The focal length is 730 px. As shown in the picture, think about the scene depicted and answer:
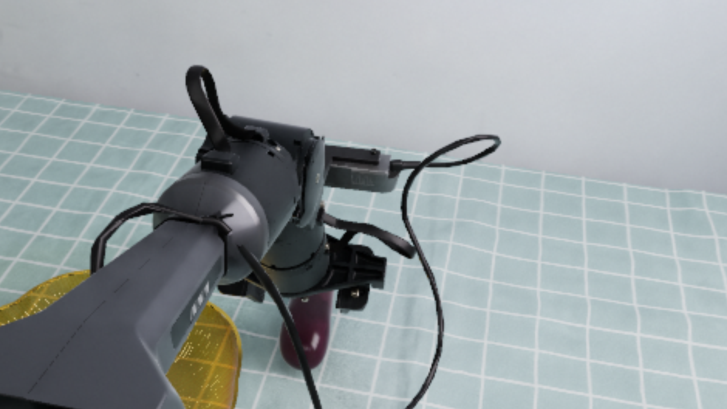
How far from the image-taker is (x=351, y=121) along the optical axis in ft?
2.959

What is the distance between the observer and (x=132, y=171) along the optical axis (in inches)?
33.56

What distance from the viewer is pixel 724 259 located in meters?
0.768

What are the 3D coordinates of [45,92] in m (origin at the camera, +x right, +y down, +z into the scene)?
(-0.421, -0.148, 0.977)

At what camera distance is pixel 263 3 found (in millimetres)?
823

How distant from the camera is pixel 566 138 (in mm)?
852

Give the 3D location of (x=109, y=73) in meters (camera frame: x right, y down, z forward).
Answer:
(-0.323, -0.166, 0.934)

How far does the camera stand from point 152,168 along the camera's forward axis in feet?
2.807

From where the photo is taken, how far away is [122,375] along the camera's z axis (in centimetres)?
22.8

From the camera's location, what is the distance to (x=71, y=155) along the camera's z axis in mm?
872

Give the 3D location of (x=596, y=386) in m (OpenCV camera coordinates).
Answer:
(0.208, 0.162, 0.645)

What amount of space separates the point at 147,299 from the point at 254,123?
180mm

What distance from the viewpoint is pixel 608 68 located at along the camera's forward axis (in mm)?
785
